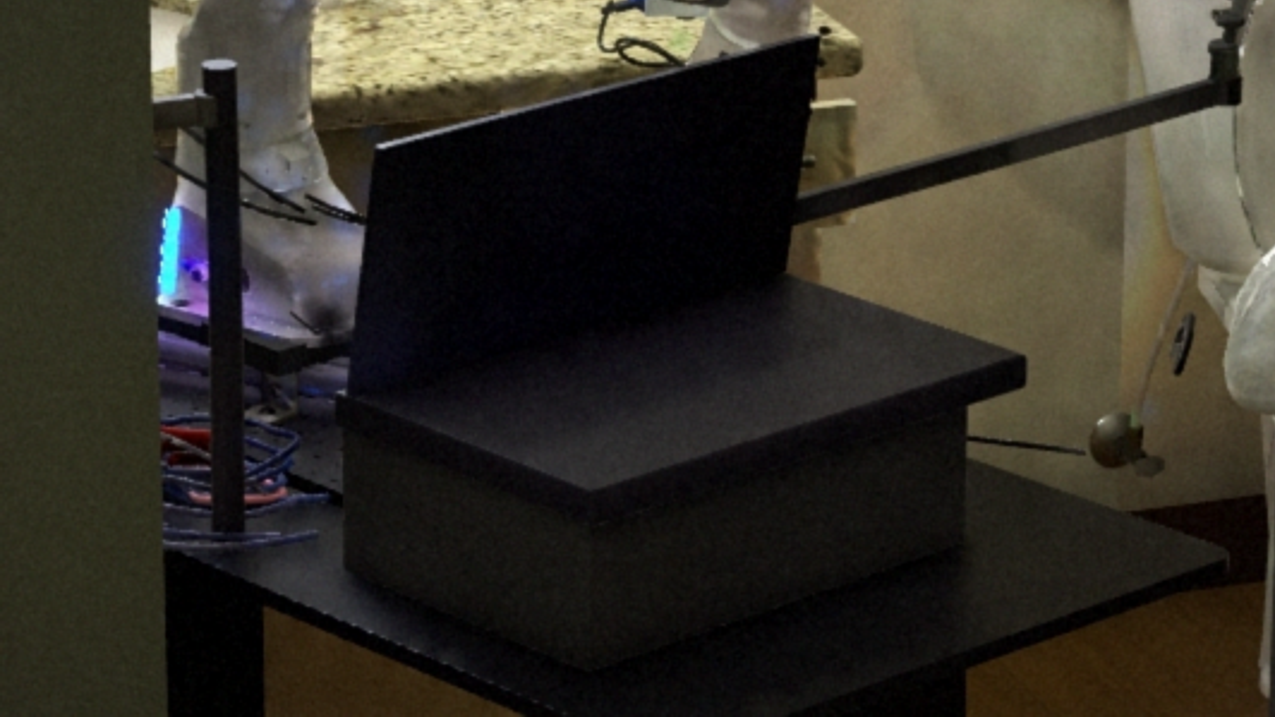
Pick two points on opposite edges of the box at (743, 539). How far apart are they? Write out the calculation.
Physical size ~ 47.4 cm
Endpoints: (342, 555), (965, 531)
Apparent size = sqrt((965 - 342)**2 + (555 - 531)**2) = 623 px
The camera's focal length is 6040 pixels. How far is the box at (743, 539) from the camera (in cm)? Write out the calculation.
Distance from the camera = focal length * physical size / apparent size = 6040 * 47.4 / 623 = 459.5 cm
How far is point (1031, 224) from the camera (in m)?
6.293
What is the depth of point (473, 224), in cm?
449.5
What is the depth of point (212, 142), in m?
4.490
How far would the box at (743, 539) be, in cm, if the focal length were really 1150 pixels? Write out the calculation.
Distance from the camera = focal length * physical size / apparent size = 1150 * 47.4 / 623 = 87.5 cm
